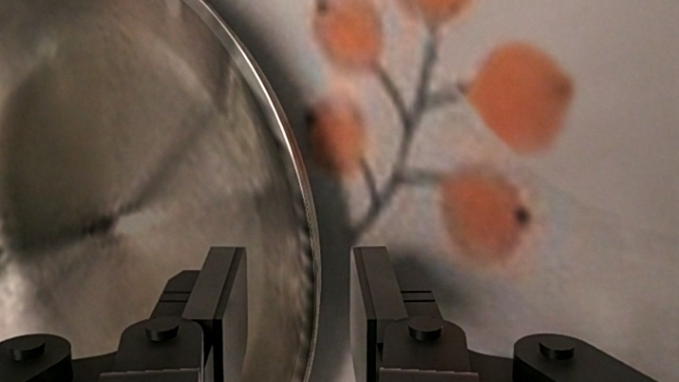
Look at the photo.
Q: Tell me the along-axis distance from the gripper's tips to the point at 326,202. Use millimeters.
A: Roughly 24 millimeters ahead of the tips.
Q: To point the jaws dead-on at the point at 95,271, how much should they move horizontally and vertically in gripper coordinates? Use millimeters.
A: It's 57 millimeters to the left and 19 millimeters down.
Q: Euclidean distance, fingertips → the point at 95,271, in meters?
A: It's 0.090 meters.
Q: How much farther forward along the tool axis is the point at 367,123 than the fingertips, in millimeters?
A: Estimated 18 millimeters.
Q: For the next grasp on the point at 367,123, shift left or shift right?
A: right
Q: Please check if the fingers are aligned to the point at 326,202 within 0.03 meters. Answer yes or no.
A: Yes.
